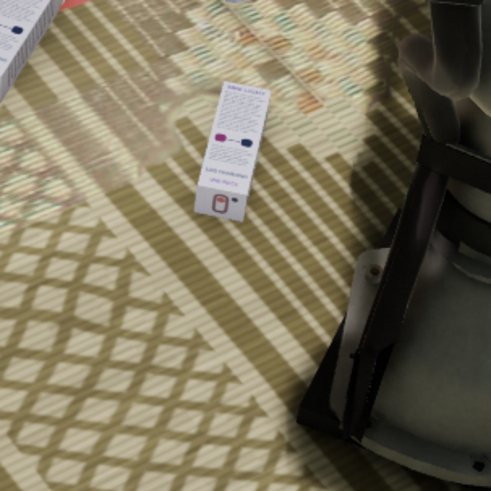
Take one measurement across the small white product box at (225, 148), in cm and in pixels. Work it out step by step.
True size ≈ 3.7 cm
Edges: (207, 145), (257, 156)
Size in pixels = √((257 - 207)² + (156 - 145)²) = 51 px
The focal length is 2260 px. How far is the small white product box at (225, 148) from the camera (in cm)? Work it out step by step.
Distance = focal length × true size / size in pixels = 2260 × 3.7 / 51 = 164.0 cm
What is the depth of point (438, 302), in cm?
146.8
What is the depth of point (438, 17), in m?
1.001
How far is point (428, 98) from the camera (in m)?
1.358
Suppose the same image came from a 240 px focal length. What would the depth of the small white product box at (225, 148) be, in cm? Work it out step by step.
Distance = focal length × true size / size in pixels = 240 × 3.7 / 51 = 17.4 cm
